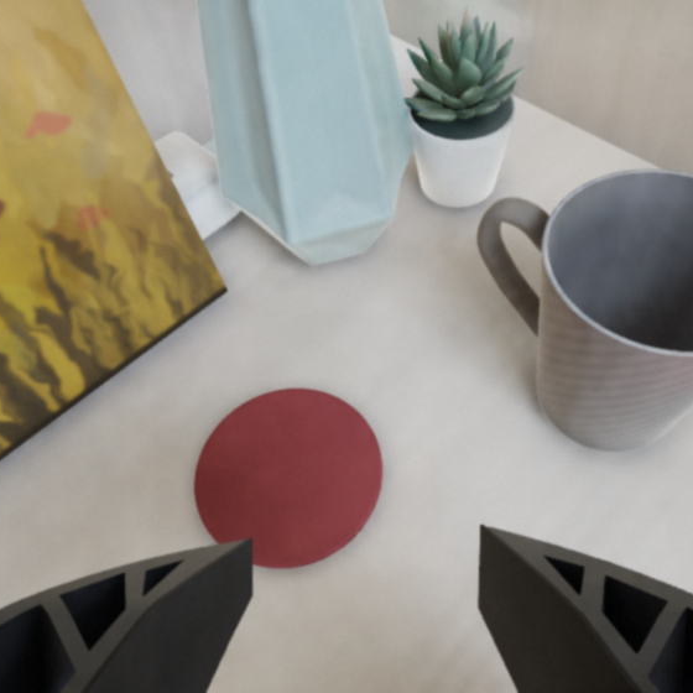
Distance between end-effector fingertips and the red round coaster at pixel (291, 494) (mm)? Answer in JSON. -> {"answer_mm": 194}
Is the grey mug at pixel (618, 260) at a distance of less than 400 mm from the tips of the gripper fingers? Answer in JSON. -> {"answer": true}
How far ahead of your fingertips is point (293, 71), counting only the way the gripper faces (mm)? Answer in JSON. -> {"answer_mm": 178}
